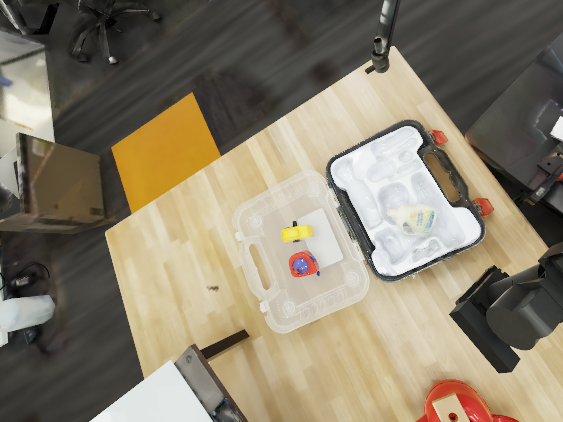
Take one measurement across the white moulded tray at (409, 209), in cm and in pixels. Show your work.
True size ≈ 26.3 cm
Endpoints: (376, 139), (433, 258)
Size in pixels = sqrt((433 - 376)^2 + (258 - 139)^2) = 132 px
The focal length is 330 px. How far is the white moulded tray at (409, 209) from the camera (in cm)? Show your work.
Distance from the camera = focal length * true size / size in pixels = 330 * 26.3 / 132 = 65.8 cm
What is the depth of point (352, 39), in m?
1.64
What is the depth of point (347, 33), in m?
1.66
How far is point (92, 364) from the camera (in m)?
1.64
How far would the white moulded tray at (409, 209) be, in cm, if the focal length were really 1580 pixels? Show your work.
Distance from the camera = focal length * true size / size in pixels = 1580 * 26.3 / 132 = 314.8 cm
